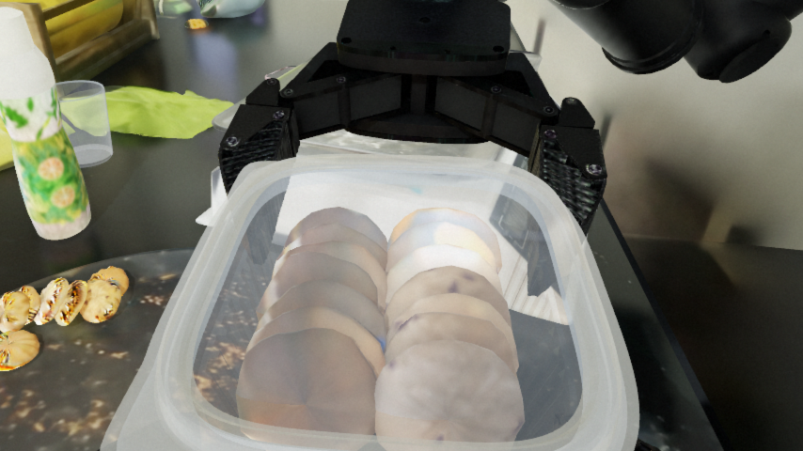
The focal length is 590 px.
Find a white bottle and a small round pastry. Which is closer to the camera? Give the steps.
White bottle: pixel (37, 126), depth ≈ 51.7 cm
Small round pastry: pixel (16, 349), depth ≈ 43.1 cm
Comparison: 43.1 < 51.7
Closer: small round pastry
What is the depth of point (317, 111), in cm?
28.6
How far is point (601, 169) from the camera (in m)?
0.236
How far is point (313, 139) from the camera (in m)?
0.530
